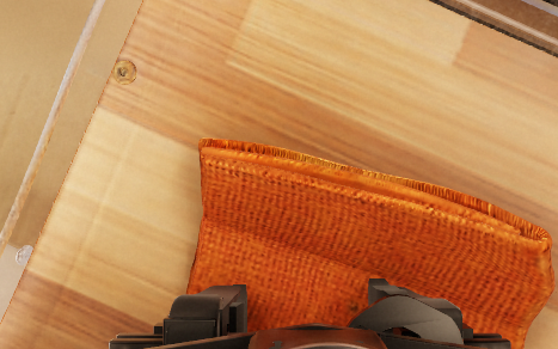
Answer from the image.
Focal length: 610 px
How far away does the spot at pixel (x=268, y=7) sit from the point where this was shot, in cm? The depth is 20 centimetres.
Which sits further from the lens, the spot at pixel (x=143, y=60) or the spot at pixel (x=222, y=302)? the spot at pixel (x=143, y=60)
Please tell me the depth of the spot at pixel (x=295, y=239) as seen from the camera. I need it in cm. Depth: 19 centimetres.
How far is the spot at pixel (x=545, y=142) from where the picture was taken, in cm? The depth is 20 centimetres.
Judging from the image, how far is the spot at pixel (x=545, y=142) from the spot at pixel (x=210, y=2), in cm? roughly 12 centimetres
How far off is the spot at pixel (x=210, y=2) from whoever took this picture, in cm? Approximately 20 centimetres.
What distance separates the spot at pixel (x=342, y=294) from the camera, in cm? 19 centimetres.
